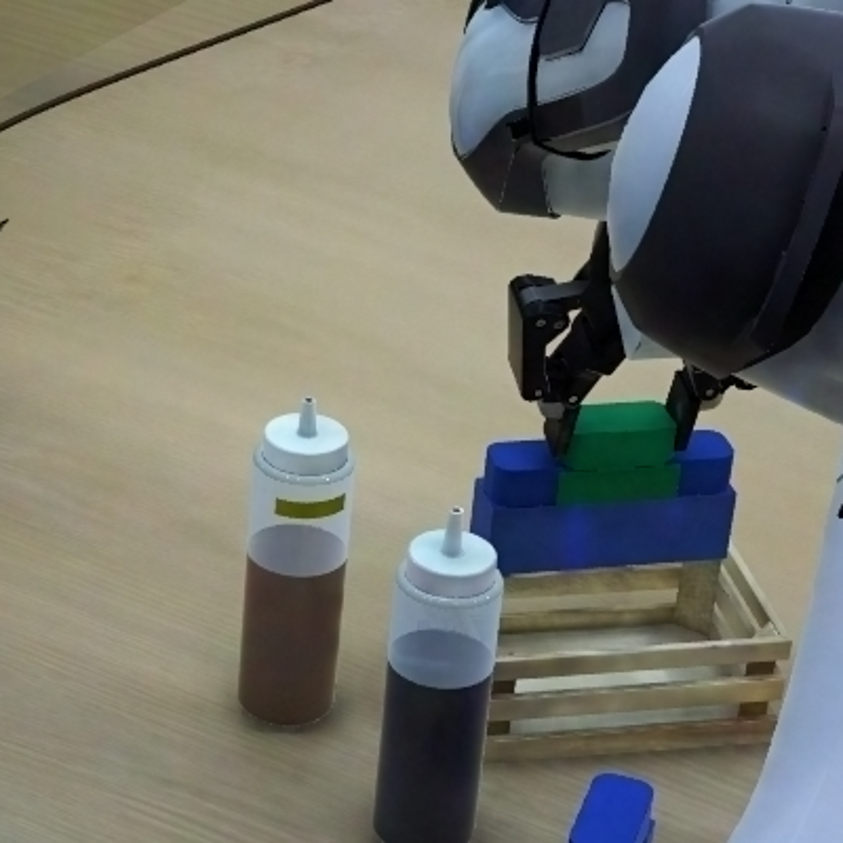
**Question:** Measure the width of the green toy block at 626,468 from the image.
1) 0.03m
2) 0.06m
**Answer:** 2)

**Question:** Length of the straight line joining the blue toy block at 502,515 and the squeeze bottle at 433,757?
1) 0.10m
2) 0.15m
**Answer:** 2)

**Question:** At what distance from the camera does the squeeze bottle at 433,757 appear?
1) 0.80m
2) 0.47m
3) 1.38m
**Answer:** 3)

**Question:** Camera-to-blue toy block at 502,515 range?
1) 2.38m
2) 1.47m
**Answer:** 2)

